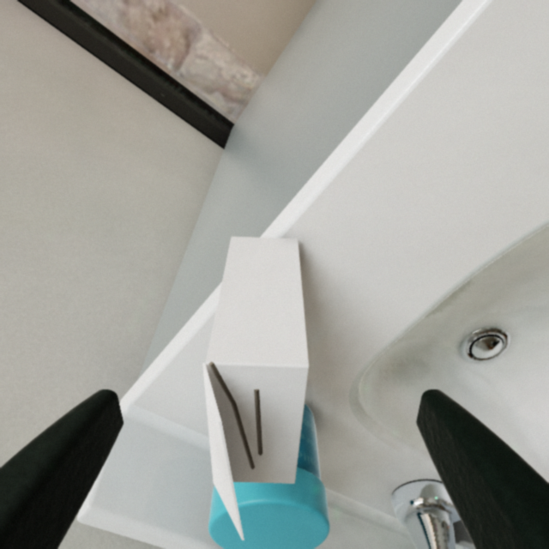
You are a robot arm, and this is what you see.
Q: Lateral offset, tool tip to the white box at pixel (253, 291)?
A: left 0.5 cm
Q: The spot at pixel (457, 14) relative to the end effector axis, up/down, as seen from the wrist camera?
A: up 10.2 cm
Q: In this wrist-cam shot, is the spot at pixel (15, 428) on the left or the right side of the fingers?
A: left
Q: left or right for the spot at pixel (395, 21)
A: right
Q: Give the along-axis distance from the fingertip plane to the white box.
A: 7.0 cm
Q: If I want the jaws centered on the spot at pixel (15, 428) vertically in the wrist view, how far up or down do I go?
A: down 12.1 cm
Q: How far ahead of the fingertips, along the gripper's axis, is the spot at pixel (15, 428)?
A: 11.1 cm
